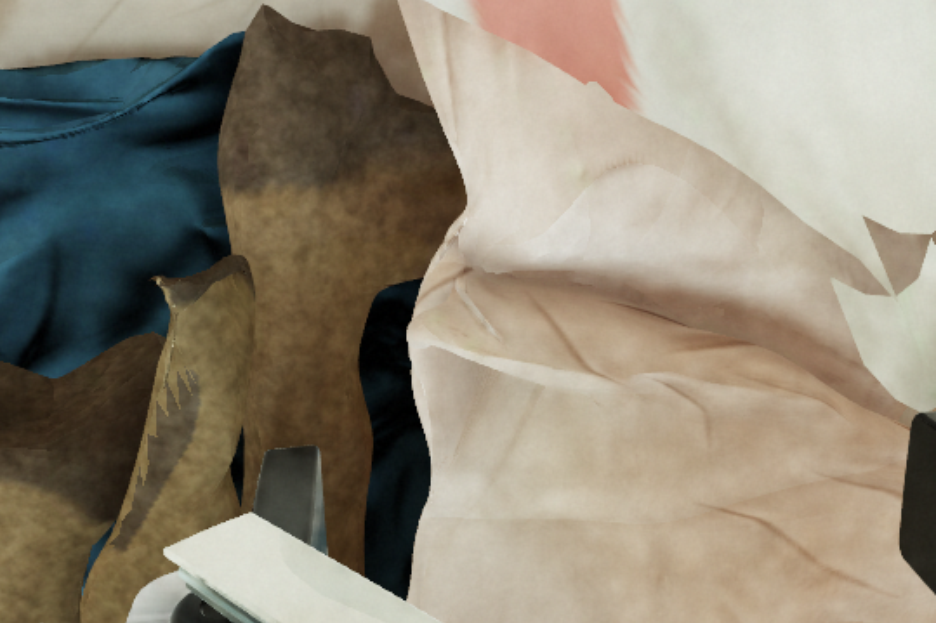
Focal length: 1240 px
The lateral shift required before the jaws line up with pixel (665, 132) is 13 mm right.
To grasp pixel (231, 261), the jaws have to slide left.
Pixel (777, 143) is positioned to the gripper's right.
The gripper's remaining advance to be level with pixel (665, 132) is 29 mm.
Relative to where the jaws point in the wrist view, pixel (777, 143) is 40 mm up.
